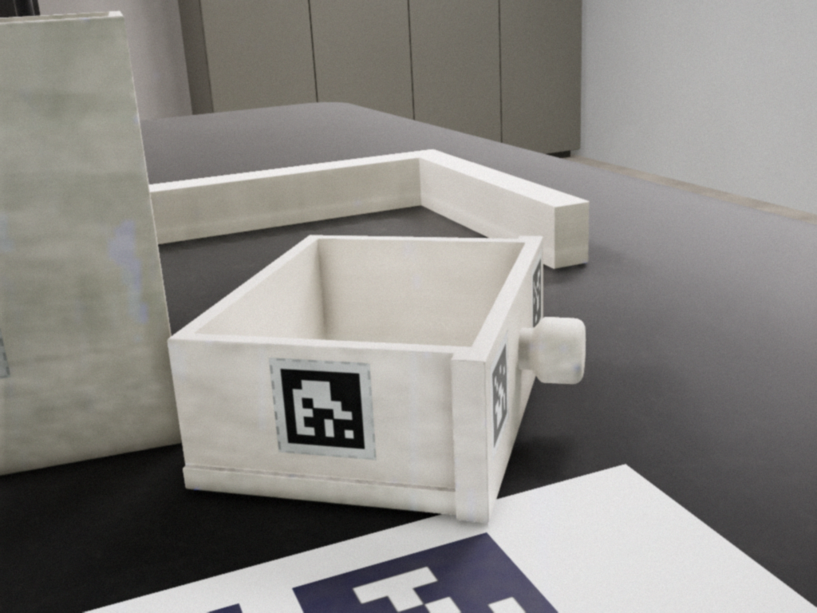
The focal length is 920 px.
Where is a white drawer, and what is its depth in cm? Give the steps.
Pixel: (285, 385)
Edges: (172, 378), (581, 379)
Apparent size = sqrt((581 - 172)^2 + (379 - 378)^2) = 409 px
Physical size: about 11.0 cm
Depth = focal length * physical size / apparent size = 920 * 11.0 / 409 = 24.7 cm
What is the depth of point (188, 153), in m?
0.760
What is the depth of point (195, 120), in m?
0.959
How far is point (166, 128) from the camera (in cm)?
91.3
